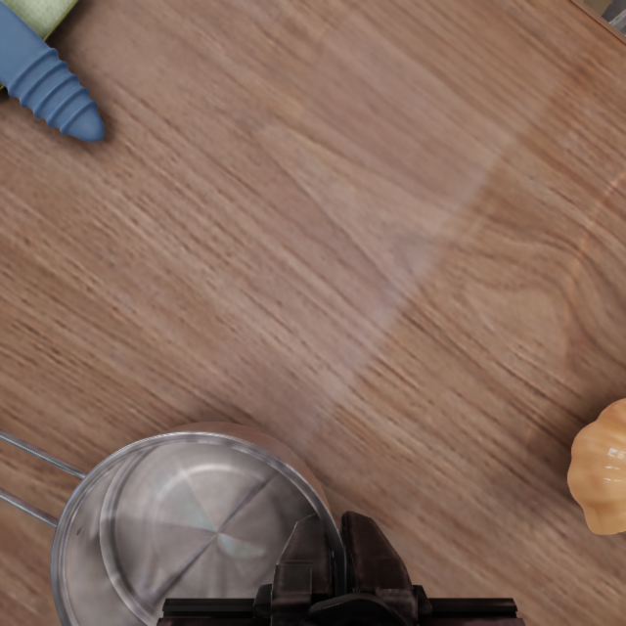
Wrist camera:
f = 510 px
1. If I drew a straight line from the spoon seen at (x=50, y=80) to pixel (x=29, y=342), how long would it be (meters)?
0.104 m
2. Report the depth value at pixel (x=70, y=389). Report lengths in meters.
0.216 m
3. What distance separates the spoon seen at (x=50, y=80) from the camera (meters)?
0.189 m
